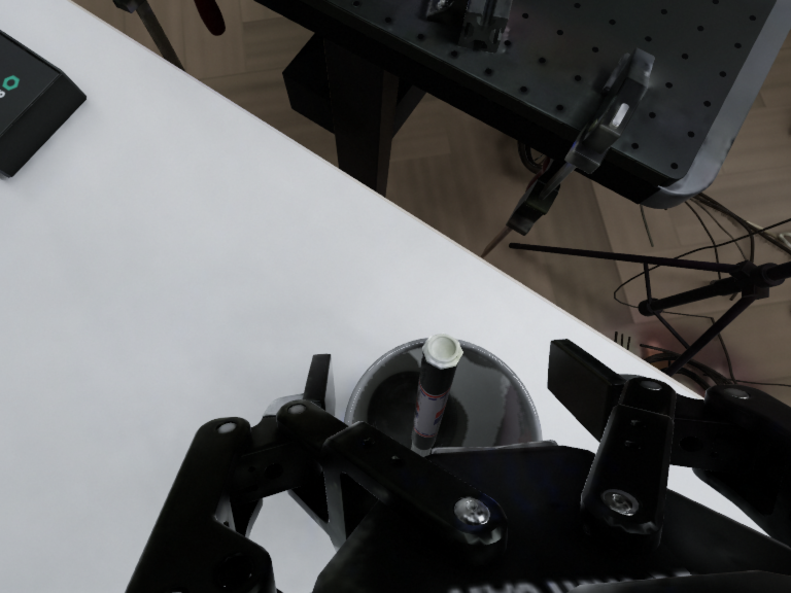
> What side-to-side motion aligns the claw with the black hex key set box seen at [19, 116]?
29.9 centimetres left.
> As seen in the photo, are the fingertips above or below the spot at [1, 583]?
Above.
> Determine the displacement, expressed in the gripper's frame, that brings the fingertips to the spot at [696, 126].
21.7 centimetres right, 11.1 centimetres up, 15.4 centimetres forward.
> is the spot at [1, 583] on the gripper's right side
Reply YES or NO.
NO.
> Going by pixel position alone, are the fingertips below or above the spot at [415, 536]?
Above.
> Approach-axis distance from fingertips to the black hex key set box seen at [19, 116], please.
19.2 centimetres.
